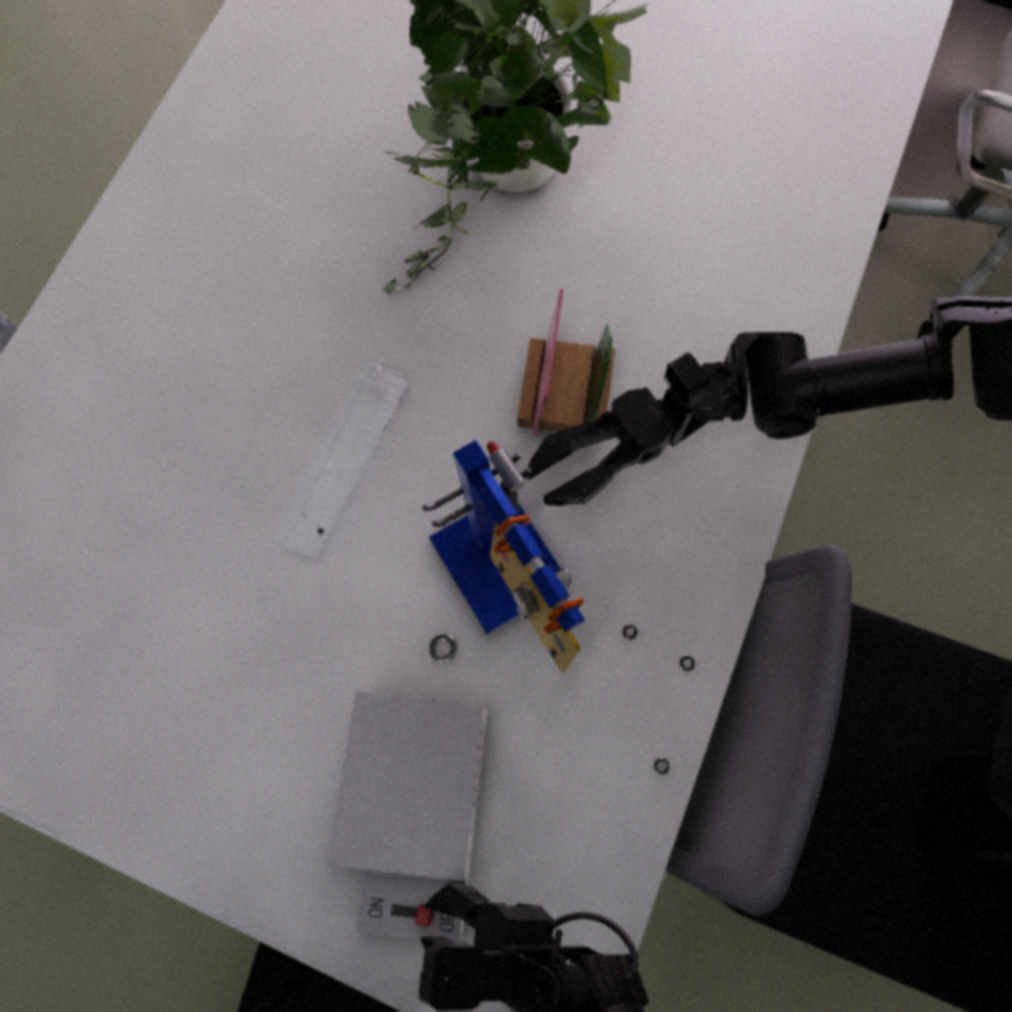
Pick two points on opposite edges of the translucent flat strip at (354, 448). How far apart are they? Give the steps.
Physical span ≈ 29.6 cm
Endpoints: (301, 554), (392, 374)
Span in pixels = √((392 - 301)² + (554 - 374)²) = 202 px
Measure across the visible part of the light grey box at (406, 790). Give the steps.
Physical span ≈ 27.0 cm
Endpoints: (390, 937), (417, 697)
Span in pixels = √((417 - 390)² + (937 - 697)²) = 242 px
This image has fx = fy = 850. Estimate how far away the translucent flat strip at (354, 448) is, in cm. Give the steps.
Distance = focal length × physical span / span in pixels = 850 × 29.6 / 202 = 124.6 cm
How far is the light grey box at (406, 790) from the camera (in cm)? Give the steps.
Distance = focal length × physical span / span in pixels = 850 × 27.0 / 242 = 94.8 cm
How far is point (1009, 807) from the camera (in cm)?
85.6
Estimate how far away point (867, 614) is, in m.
1.542
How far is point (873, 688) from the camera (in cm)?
149.8
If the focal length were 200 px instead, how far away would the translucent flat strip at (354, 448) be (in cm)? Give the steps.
Distance = focal length × physical span / span in pixels = 200 × 29.6 / 202 = 29.3 cm
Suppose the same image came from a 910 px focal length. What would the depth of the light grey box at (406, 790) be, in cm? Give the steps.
Distance = focal length × physical span / span in pixels = 910 × 27.0 / 242 = 101.5 cm
